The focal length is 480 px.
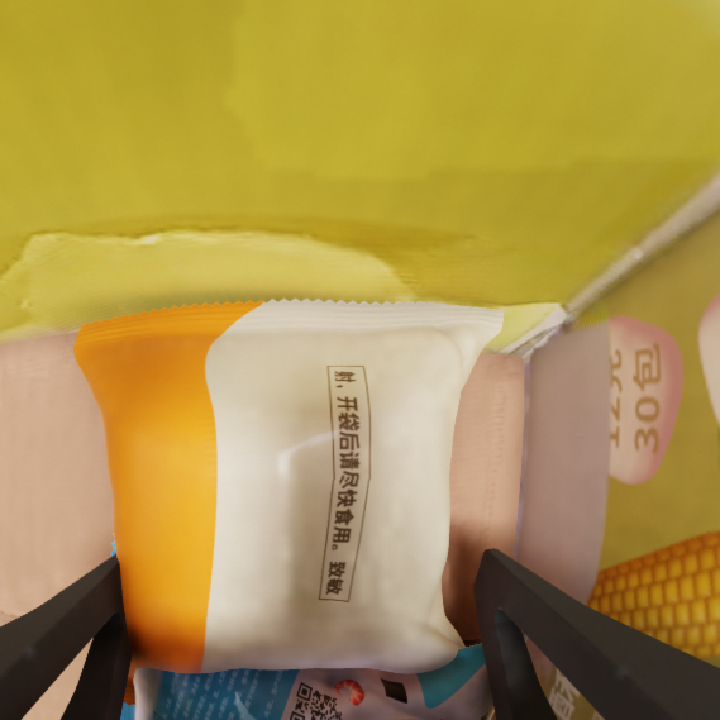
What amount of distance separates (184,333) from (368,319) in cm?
4.4

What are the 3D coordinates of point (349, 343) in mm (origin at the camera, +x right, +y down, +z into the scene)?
(-2, -4, 105)

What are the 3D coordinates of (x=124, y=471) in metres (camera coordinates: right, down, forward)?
(-0.045, 0.021, 0.083)

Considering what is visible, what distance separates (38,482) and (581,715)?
6.70 inches

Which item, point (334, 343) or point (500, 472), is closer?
point (334, 343)

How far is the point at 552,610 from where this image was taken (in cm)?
7.2

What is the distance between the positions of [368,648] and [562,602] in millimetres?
41

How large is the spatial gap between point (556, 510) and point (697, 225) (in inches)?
3.22

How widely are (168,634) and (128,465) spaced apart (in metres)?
0.04

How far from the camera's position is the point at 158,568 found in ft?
0.27

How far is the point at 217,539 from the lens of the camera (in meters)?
0.08

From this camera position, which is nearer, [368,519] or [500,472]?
[368,519]

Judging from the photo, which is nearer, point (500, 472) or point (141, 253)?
point (141, 253)

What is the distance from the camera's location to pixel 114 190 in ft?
0.24

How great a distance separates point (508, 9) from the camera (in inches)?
1.78

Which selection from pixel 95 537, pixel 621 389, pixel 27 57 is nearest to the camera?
pixel 27 57

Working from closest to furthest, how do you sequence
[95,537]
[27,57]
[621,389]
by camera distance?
[27,57] → [621,389] → [95,537]

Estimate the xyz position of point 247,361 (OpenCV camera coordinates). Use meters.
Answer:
(-0.023, 0.000, 0.098)

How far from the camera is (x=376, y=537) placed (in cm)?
8.5

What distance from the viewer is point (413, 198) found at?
0.08 metres

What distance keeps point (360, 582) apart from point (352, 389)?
0.04 m

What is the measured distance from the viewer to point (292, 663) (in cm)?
8.8

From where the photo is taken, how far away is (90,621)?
7.0 cm
